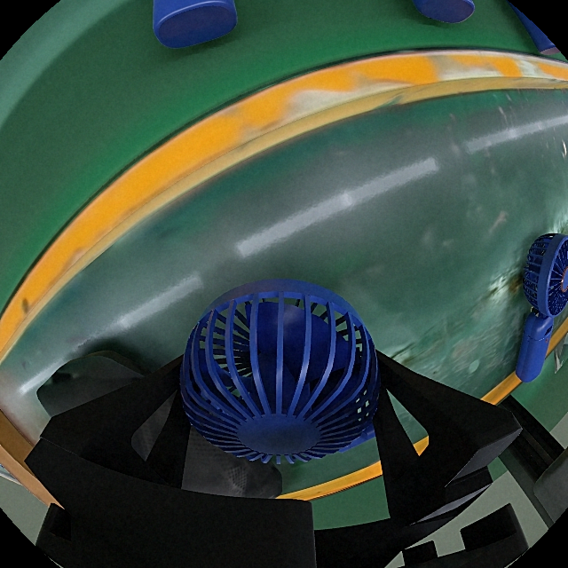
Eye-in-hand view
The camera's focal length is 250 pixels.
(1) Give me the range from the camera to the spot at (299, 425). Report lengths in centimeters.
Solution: About 7.2 centimeters.
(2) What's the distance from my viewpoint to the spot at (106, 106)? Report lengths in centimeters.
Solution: About 10.0 centimeters.
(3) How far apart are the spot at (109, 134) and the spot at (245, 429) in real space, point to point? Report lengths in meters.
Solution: About 0.173 meters.
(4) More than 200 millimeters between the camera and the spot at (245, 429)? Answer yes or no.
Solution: No.
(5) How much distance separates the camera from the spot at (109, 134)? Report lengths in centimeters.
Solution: About 10.7 centimeters.
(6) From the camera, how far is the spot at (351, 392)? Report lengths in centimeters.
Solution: About 7.1 centimeters.
